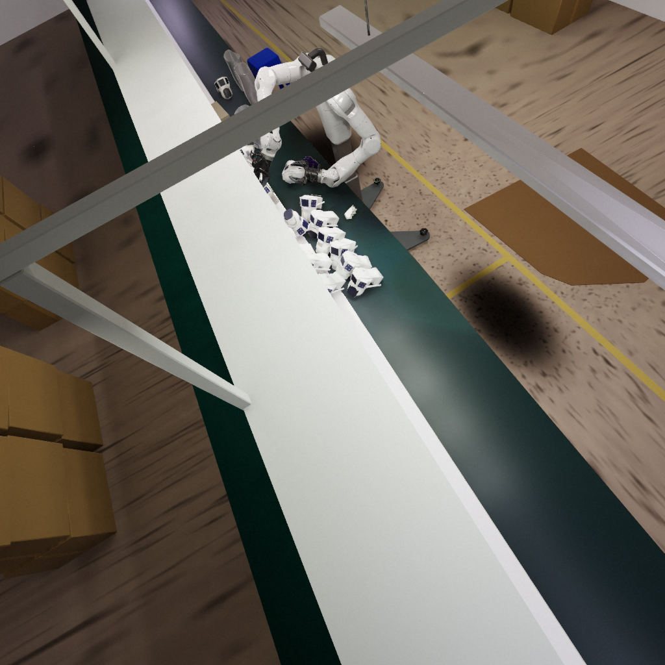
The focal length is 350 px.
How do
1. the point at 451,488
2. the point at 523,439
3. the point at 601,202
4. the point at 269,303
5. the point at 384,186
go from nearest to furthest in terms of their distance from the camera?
the point at 601,202, the point at 451,488, the point at 269,303, the point at 523,439, the point at 384,186

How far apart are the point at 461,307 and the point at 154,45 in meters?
2.870

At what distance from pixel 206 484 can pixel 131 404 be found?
0.971m

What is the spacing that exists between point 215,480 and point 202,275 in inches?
62.78

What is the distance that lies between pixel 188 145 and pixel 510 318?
2.440 metres

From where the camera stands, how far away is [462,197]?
9.789 ft

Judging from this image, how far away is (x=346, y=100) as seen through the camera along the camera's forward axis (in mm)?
1803

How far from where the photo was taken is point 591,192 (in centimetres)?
53.7

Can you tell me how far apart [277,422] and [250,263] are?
0.662 metres

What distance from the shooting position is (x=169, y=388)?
2.809 metres

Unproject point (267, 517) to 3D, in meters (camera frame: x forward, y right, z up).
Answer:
(1.541, -0.285, -0.808)

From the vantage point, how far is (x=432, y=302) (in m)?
1.804

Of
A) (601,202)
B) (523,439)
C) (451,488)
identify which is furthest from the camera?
(523,439)

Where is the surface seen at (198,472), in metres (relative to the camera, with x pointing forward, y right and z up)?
(2.467, -0.939, -0.979)

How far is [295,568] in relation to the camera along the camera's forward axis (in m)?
1.436

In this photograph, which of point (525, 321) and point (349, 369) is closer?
point (349, 369)

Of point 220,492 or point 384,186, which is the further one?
point 384,186

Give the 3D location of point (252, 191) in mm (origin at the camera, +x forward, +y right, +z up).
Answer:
(1616, -368, 644)

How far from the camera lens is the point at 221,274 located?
1444 millimetres

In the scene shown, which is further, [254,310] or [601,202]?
[254,310]

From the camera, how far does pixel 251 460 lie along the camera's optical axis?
1662 millimetres

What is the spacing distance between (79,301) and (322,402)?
0.719 meters

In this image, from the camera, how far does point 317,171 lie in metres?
2.167
